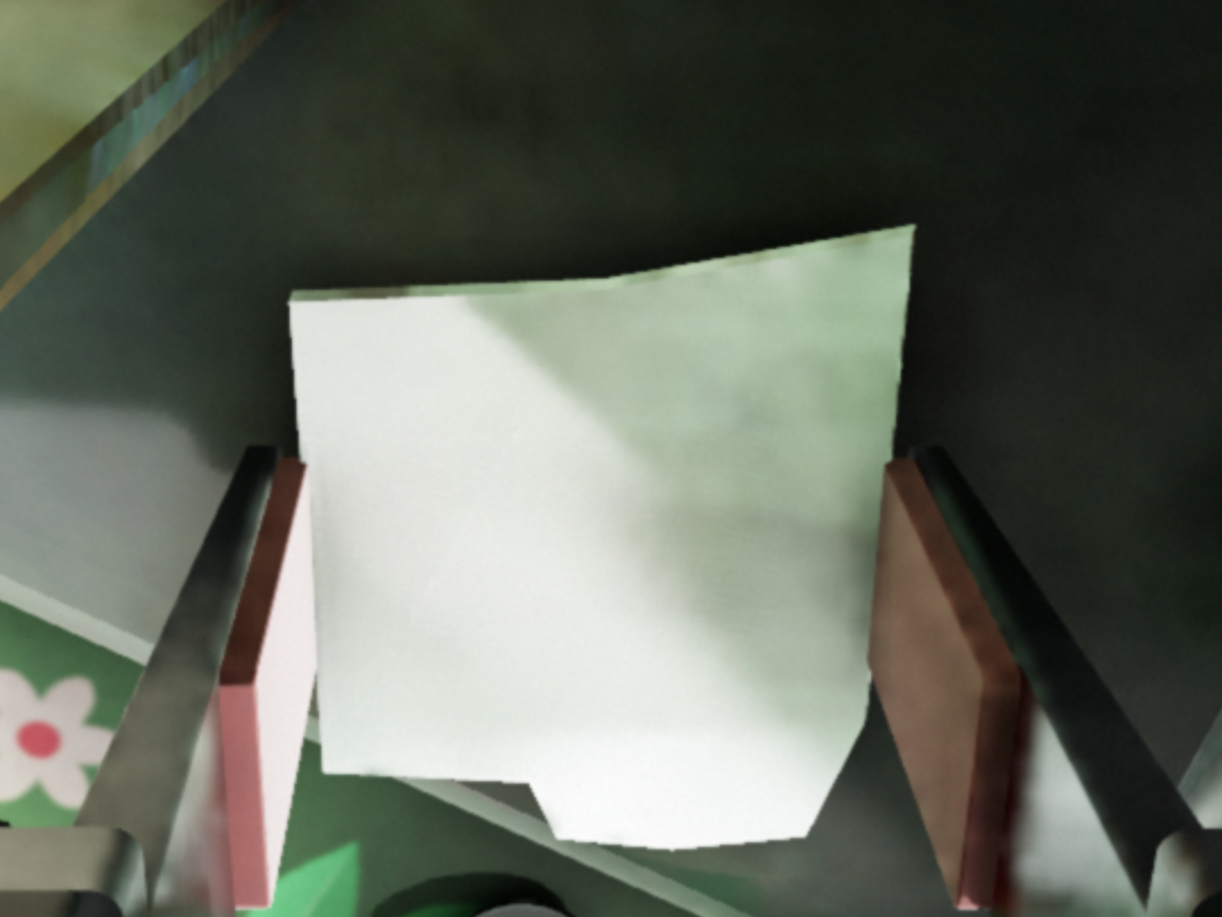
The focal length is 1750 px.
The real width of the white paper scrap is roughly two inches.
